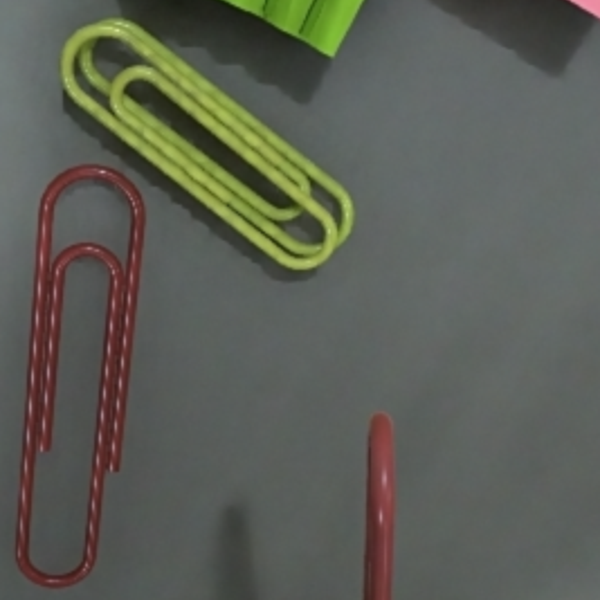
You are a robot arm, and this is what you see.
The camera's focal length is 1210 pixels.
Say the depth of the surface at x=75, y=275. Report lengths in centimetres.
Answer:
12.5 centimetres
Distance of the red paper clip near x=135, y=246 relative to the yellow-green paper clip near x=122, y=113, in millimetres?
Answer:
14 millimetres
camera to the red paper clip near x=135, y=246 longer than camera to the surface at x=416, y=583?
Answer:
no
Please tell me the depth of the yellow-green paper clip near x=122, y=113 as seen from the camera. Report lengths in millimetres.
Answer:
115 millimetres
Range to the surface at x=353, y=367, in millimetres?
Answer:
133 millimetres
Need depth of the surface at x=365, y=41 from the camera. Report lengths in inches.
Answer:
4.7 inches
